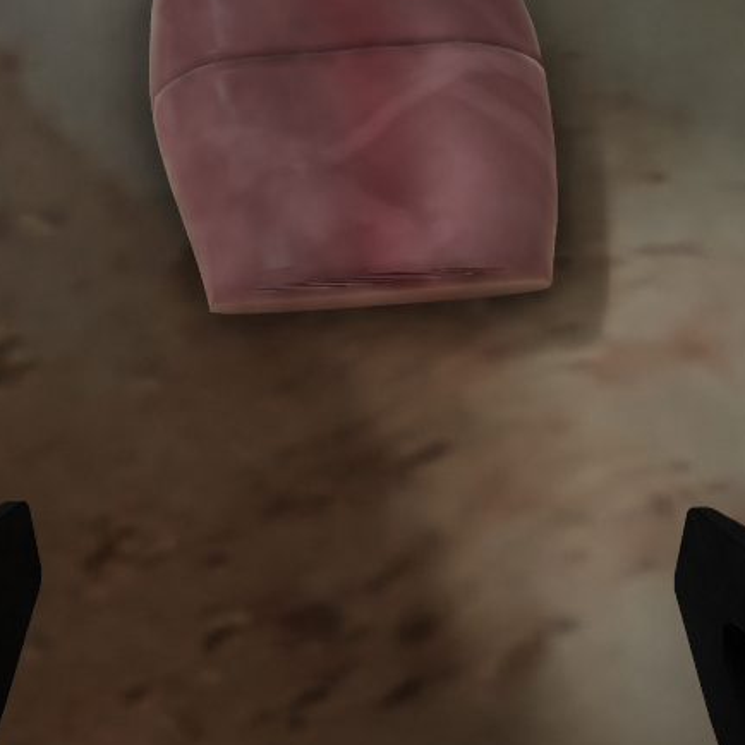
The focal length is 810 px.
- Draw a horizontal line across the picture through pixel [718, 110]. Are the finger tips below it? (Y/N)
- Y.
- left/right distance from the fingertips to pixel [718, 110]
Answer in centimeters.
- Right 8.4 centimeters.
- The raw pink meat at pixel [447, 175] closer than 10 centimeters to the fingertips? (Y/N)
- Y.
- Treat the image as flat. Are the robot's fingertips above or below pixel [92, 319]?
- Below.
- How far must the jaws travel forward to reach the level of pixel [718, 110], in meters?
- 0.104 meters.
